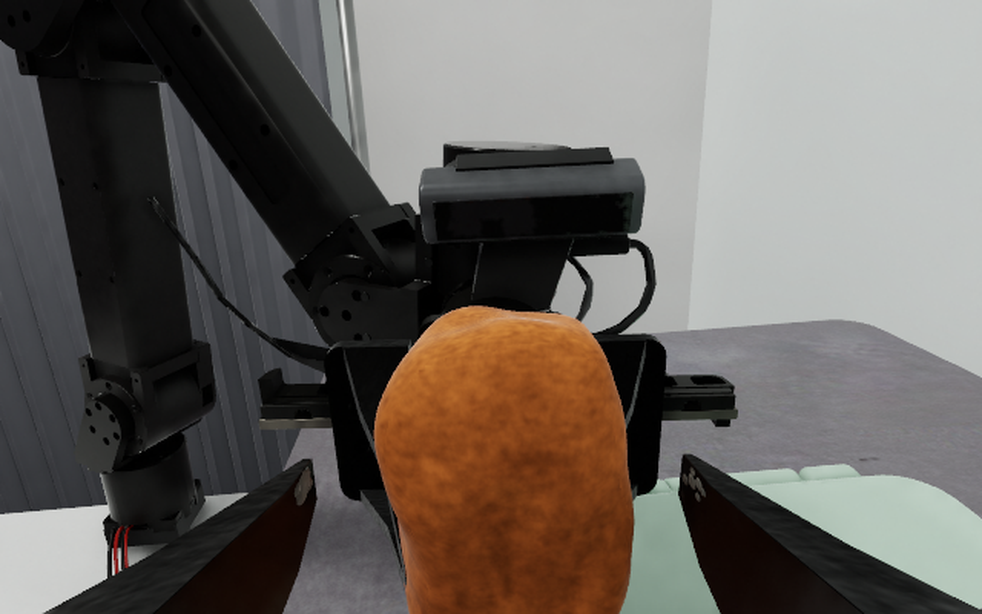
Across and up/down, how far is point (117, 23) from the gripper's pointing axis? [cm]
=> It's 21.7 centimeters left and 12.1 centimeters up in the gripper's frame.
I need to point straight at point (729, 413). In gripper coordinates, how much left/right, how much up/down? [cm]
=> The in-plane displacement from the gripper axis to point (729, 413) amounts to 8.4 centimeters right and 2.8 centimeters down.
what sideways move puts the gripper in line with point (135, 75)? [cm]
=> I'd say 21.6 centimeters left.
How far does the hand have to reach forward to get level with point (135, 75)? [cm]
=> Looks like 27.9 centimeters.
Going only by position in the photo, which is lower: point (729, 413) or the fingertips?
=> In the photo, the fingertips appear lower than point (729, 413).
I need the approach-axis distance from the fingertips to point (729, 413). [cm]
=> Point (729, 413) is 8.0 centimeters ahead.
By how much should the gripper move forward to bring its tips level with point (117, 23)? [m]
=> 0.272 meters in the pointing direction.
